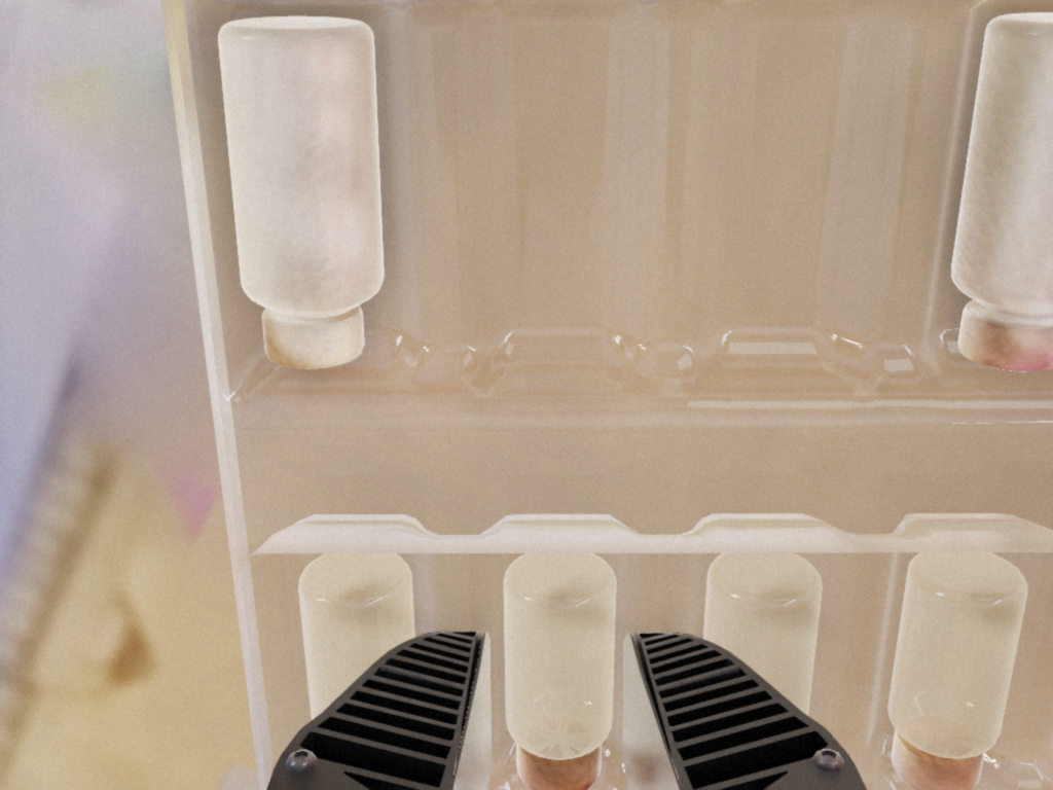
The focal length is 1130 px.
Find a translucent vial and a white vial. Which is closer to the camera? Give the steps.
Translucent vial: pixel (544, 608), depth ≈ 17.7 cm
White vial: pixel (334, 220), depth ≈ 15.2 cm
Depths: 15.2 < 17.7
Closer to the camera: white vial
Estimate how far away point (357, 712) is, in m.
0.16
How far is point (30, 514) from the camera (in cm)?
20.0
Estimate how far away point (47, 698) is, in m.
0.22
